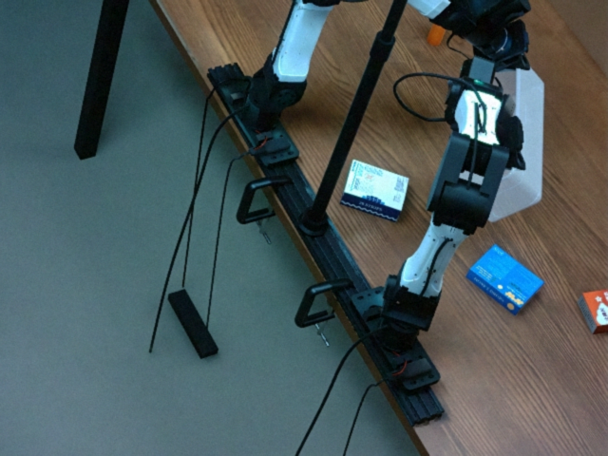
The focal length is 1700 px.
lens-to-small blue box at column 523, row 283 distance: 299 centimeters.
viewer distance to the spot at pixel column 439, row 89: 327 centimeters.
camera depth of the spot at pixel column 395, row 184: 304 centimeters.
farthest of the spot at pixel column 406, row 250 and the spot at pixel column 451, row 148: The spot at pixel column 406, row 250.
